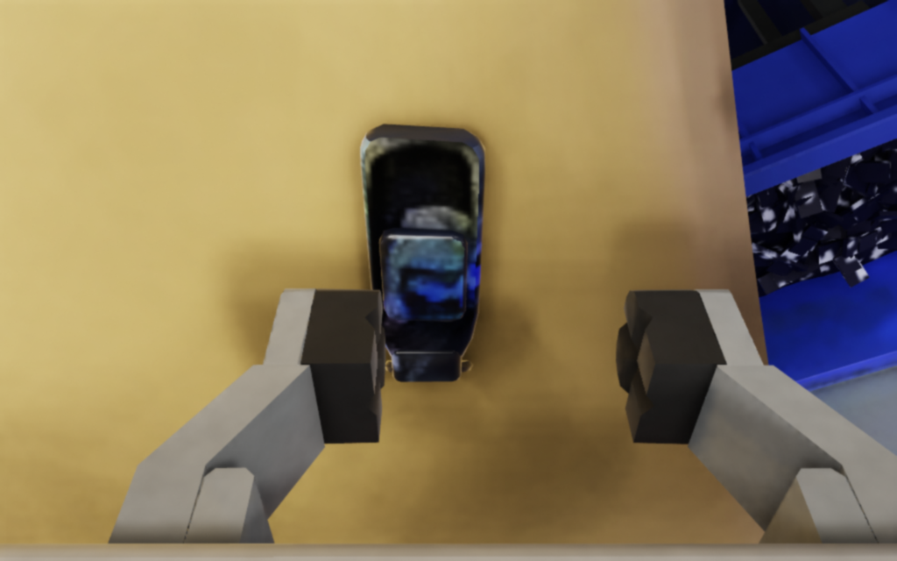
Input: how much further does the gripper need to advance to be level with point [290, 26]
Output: Moving straight along its axis, the tool tip reaches the level of point [290, 26] after 3.1 cm.
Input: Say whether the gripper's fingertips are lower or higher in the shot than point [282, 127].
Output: In the shot, the gripper's fingertips appear lower than point [282, 127].
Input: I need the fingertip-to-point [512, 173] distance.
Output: The separation between the fingertips and point [512, 173] measures 3.2 cm.
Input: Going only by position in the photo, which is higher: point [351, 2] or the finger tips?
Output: Point [351, 2] is higher in the photo.
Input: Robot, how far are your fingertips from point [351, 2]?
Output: Straight-line range from the fingertips to point [351, 2]: 5.5 cm.
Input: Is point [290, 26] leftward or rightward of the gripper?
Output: The lateral correction needed for point [290, 26] is to the left.
